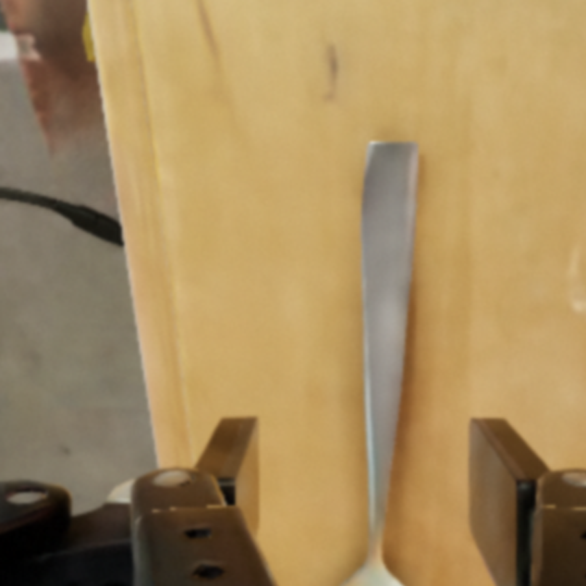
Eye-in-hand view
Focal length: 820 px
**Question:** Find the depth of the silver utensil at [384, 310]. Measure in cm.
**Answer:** 23.0 centimeters, roughly.

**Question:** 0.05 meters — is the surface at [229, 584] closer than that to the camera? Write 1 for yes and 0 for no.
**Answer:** 0

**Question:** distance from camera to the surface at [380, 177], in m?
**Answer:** Roughly 0.217 meters.

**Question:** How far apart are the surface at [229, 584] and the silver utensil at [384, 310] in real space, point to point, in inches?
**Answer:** It's about 6.4 inches.

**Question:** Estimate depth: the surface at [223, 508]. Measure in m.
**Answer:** 0.091 meters, roughly.

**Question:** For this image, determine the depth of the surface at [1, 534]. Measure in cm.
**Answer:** 9.9 centimeters or so.

